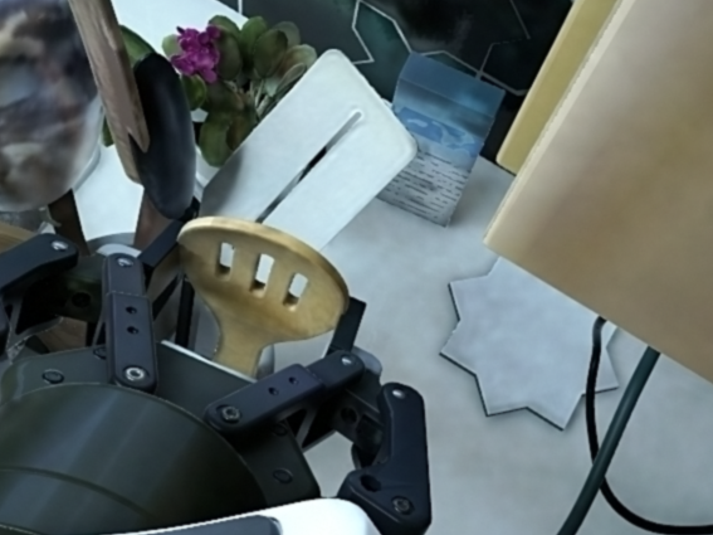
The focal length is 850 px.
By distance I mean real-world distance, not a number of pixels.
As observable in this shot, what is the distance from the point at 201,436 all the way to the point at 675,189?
0.344 feet

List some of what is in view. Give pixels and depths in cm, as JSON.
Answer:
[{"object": "black utensil", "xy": [169, 136], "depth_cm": 40.4}, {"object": "wooden utensil", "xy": [113, 72], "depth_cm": 36.0}, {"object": "white turner", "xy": [244, 199], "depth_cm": 43.6}, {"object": "wooden spoon", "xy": [242, 319], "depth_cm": 33.6}]

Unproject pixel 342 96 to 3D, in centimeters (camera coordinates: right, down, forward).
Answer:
(-0.6, -8.1, 40.6)

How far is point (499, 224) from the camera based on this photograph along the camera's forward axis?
186mm

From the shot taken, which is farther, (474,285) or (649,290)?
(474,285)

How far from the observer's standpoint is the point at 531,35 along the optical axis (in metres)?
0.576

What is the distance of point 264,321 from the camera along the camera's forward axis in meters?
0.330

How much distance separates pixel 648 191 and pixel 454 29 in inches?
19.24

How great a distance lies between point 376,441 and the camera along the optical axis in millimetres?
261

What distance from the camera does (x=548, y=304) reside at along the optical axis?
0.659 m

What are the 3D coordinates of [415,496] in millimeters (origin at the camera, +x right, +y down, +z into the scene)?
(15, 59, 221)

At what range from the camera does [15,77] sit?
360mm

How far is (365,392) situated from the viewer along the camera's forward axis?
0.860ft

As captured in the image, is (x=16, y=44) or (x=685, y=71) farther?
(x=16, y=44)

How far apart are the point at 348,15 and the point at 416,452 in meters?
0.496

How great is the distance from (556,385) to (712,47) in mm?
537

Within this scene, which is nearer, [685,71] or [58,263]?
[685,71]

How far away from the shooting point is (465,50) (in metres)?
0.624
